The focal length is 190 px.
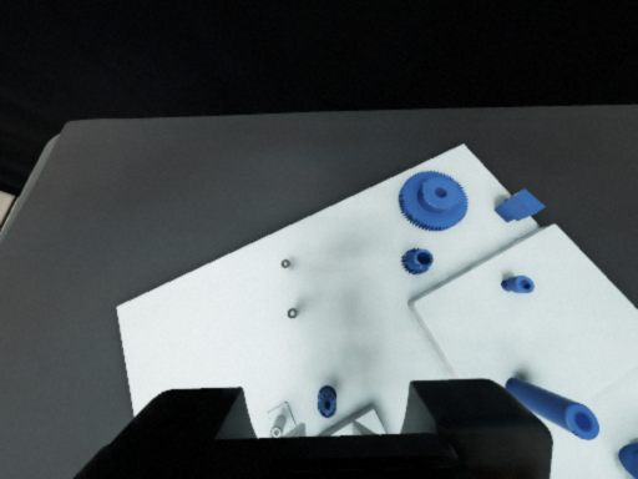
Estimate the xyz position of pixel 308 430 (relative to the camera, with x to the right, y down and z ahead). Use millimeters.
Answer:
(-8, 141, 143)

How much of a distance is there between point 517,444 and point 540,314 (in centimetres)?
18.0

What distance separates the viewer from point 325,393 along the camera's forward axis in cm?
13.9

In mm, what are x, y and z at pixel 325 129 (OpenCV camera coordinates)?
(8, -134, 235)

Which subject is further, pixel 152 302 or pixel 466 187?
pixel 466 187

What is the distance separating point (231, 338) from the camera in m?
0.163

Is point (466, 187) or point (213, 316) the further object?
point (466, 187)

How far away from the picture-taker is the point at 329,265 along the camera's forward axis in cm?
17.9

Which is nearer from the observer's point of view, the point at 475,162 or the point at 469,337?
the point at 469,337

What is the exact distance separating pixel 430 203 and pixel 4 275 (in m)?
0.417

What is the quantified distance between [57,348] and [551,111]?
57.2cm

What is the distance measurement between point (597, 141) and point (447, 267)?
9.62 inches

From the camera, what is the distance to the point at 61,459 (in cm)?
14.7

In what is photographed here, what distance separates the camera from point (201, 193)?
21.3 centimetres

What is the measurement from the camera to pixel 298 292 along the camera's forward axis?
0.173 meters

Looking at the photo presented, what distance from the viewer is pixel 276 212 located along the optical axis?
204 mm

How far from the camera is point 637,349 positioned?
141mm

